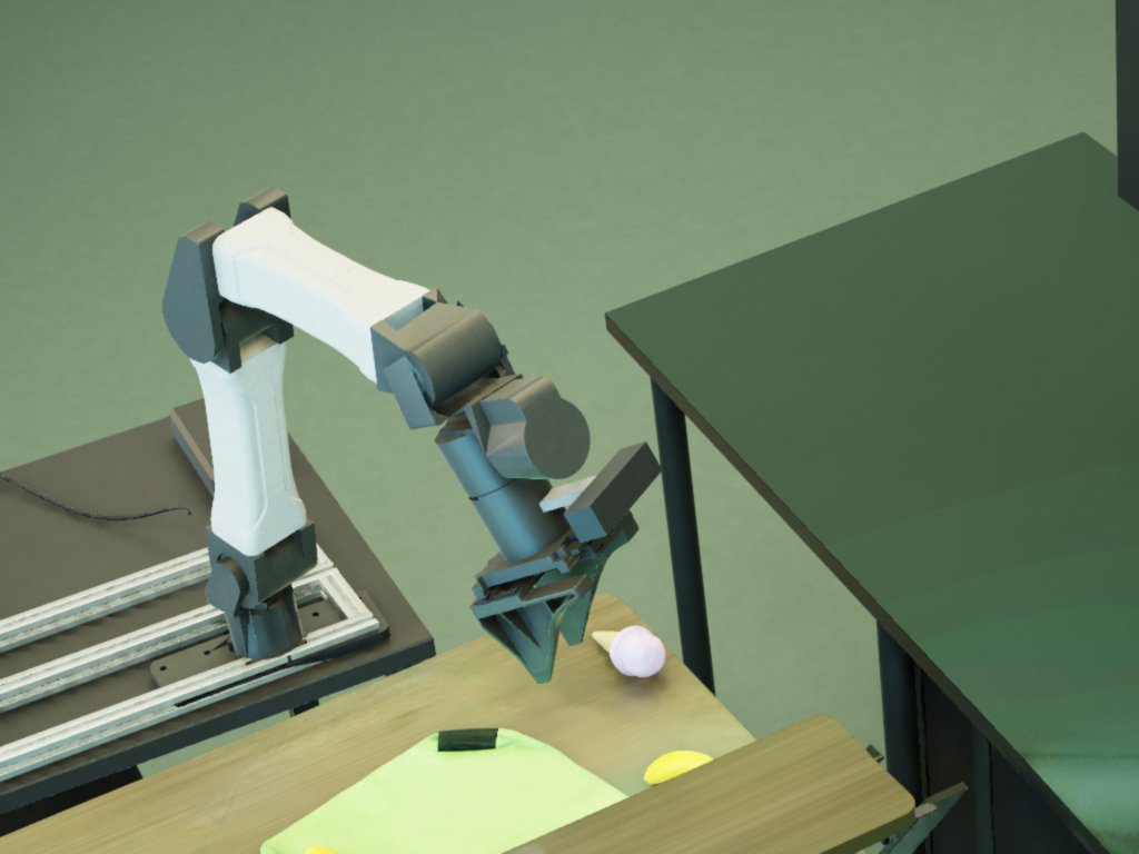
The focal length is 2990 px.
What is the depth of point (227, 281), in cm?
225.6
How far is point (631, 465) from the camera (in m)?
2.134
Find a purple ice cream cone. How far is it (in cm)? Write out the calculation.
Location: (626, 652)
Opposite edges: (613, 662), (650, 632)
Apparent size = √((650 - 613)² + (662 - 632)²) = 48 px
True size ≈ 4.0 cm
Depth = focal length · true size / apparent size = 2990 · 4.0 / 48 = 249.2 cm
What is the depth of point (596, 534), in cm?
209.8
